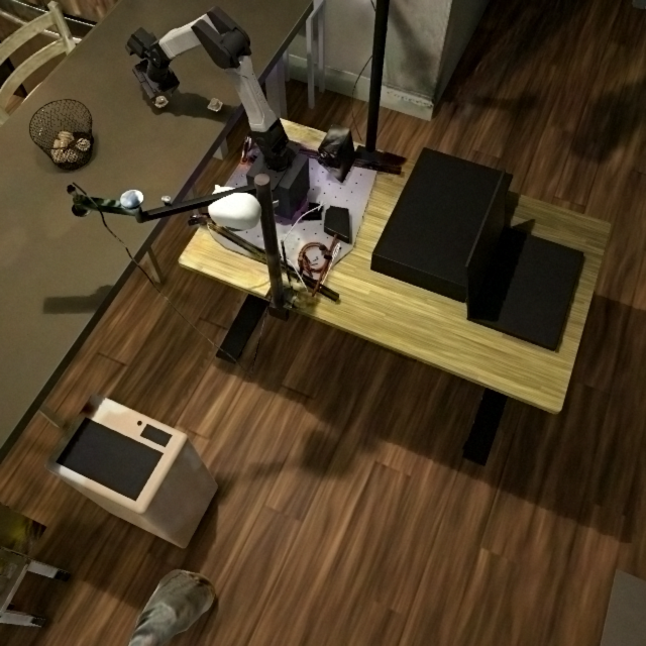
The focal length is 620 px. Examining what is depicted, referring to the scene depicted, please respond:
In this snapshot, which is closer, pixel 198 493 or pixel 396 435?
pixel 198 493

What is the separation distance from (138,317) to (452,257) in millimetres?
1450

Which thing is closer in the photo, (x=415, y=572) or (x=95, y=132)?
(x=95, y=132)

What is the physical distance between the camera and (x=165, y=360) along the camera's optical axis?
2553 mm

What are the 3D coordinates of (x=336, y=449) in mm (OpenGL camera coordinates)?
(52, -484, -2372)

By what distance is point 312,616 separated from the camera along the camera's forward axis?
209.6cm

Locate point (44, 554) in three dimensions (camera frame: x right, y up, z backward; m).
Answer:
(-0.983, -0.819, -2.193)

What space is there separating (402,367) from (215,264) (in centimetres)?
97.9

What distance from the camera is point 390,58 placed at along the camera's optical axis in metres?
2.997

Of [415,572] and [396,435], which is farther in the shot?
[396,435]

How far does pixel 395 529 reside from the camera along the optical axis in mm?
2230

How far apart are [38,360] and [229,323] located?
1.138 metres

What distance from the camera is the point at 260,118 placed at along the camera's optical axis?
1.683 meters

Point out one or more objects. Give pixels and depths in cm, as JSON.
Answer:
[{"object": "thin black panel", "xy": [535, 271], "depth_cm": 186.0}, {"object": "wooden chair", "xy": [23, 68], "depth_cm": 218.8}, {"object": "boxy appliance", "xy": [117, 465], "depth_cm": 173.5}, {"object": "power brick", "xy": [337, 226], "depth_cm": 191.4}, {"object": "black mesh bin", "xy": [88, 157], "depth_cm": 186.4}]

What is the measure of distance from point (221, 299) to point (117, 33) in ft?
3.561

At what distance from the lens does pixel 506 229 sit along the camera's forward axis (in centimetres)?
193.3

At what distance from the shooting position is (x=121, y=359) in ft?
8.386

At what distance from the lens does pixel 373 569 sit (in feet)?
7.105
